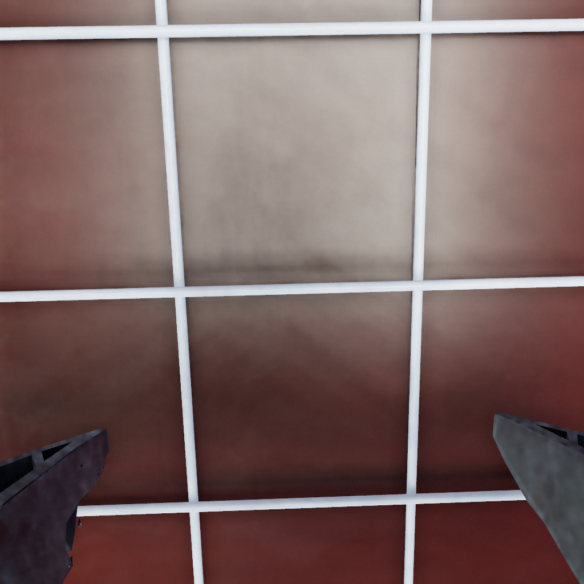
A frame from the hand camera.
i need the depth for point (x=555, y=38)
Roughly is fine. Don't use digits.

Five inches

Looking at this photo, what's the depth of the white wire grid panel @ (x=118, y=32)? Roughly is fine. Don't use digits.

Five inches

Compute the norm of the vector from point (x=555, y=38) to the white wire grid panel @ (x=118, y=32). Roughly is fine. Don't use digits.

Three inches

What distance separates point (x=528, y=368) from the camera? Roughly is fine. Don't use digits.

Six inches

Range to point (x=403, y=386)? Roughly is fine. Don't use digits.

Six inches

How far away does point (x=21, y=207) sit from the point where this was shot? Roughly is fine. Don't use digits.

Five inches

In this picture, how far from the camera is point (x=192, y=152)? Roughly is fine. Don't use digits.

Five inches

